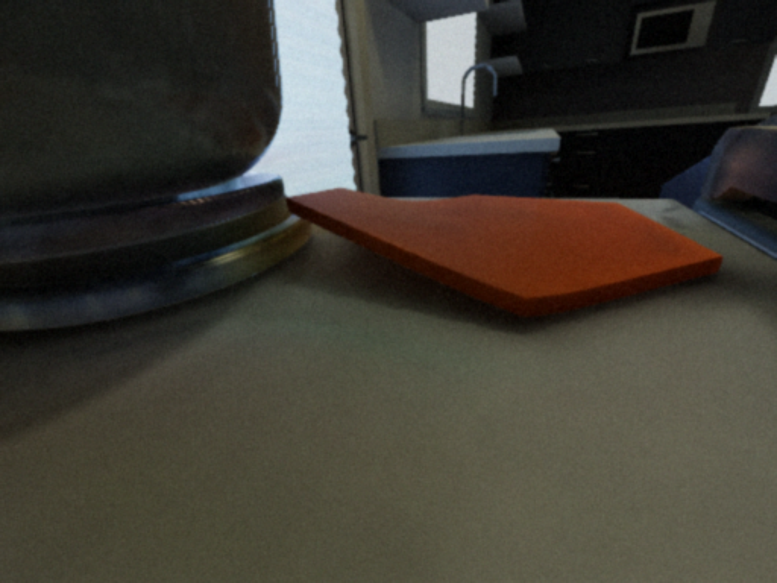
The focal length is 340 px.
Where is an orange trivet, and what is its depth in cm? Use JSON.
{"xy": [553, 240], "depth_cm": 14.8}
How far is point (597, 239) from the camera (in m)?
0.146
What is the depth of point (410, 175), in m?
1.306
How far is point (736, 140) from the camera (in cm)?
16.7
